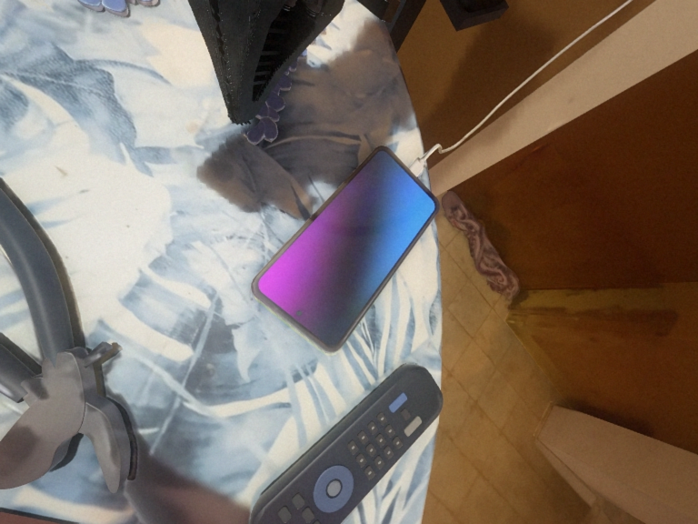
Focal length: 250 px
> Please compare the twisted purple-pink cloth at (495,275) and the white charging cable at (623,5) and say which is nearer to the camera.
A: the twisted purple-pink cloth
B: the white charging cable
B
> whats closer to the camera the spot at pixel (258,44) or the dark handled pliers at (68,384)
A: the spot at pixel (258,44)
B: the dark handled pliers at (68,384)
A
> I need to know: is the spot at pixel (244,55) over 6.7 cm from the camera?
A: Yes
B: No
A
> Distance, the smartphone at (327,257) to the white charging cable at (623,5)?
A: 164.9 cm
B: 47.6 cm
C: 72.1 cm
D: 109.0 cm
B
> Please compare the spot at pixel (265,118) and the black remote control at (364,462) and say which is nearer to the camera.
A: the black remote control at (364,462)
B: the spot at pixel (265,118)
A
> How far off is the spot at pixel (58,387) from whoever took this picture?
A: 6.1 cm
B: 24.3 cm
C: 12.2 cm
C
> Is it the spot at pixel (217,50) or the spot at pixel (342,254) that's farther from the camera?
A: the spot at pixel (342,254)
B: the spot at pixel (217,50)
A
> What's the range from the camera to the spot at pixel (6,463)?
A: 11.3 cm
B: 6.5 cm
A
